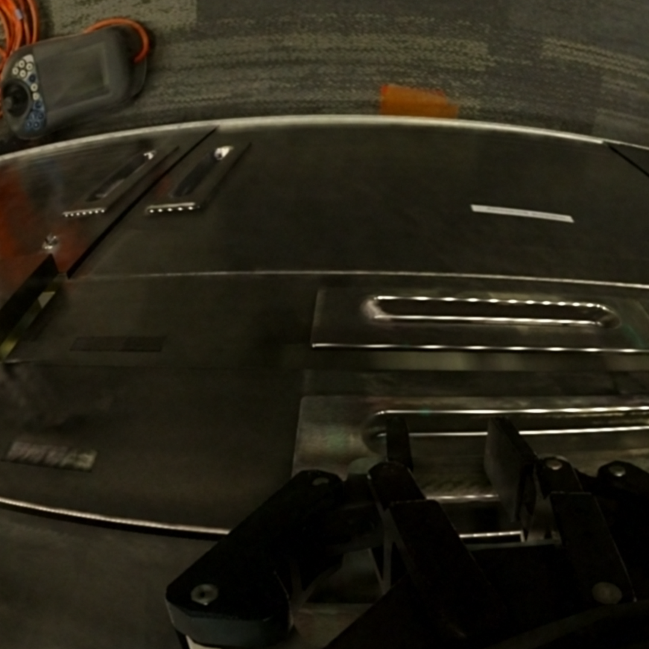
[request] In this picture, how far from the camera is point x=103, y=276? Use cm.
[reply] 30.6 cm
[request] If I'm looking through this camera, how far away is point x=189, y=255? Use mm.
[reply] 319 mm
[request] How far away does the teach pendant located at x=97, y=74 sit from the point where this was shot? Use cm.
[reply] 67.5 cm
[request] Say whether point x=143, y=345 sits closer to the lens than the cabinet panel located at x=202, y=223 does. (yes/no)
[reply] Yes
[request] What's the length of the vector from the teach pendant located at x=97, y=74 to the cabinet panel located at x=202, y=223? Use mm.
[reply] 553 mm
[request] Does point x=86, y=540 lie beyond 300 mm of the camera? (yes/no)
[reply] No
